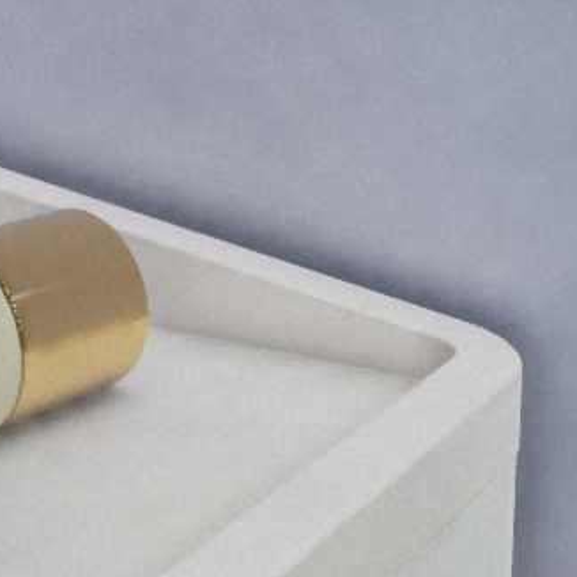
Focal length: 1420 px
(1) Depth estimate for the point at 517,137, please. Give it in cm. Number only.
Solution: 32.8
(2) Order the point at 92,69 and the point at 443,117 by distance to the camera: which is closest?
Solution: point at 443,117
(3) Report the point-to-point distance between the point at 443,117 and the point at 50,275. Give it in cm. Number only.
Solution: 10.3
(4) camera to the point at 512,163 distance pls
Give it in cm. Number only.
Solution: 33.0
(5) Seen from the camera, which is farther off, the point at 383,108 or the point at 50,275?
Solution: point at 383,108
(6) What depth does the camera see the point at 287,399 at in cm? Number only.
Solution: 32.1
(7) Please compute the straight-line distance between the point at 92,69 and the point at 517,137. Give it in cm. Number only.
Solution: 12.5
